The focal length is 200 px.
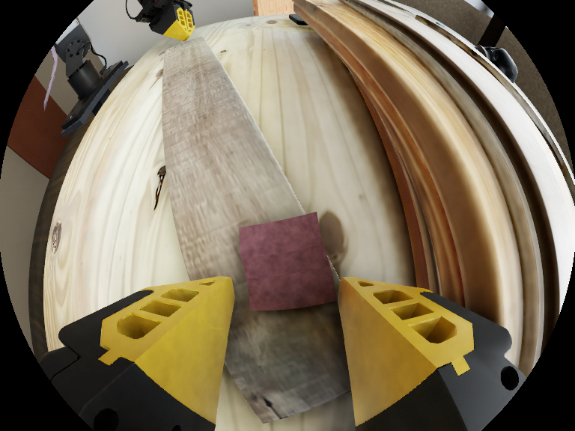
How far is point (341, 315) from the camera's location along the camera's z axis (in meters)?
0.08

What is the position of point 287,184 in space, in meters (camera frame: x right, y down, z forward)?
(0.000, -0.017, 0.107)

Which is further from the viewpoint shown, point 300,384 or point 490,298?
point 300,384

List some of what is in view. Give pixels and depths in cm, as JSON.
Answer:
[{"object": "wooden board", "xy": [492, 274], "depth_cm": 3.2}]

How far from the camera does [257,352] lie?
0.256 feet

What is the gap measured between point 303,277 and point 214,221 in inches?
2.10

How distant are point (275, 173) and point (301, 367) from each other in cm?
10.2

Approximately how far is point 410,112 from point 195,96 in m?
0.17

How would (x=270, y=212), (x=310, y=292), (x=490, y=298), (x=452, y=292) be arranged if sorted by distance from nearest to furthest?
(x=490, y=298) < (x=452, y=292) < (x=310, y=292) < (x=270, y=212)

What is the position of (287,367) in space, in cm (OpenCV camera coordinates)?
(0.0, 7.2, 7.5)

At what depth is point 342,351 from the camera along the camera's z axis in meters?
0.08

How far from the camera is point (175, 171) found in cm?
11.1

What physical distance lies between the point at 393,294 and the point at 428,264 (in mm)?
37

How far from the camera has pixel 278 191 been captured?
4.16 inches

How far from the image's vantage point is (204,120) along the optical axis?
12.7cm

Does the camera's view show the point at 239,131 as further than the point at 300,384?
Yes

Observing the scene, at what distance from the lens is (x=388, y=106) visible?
3.21 inches

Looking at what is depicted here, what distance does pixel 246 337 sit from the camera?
80 mm
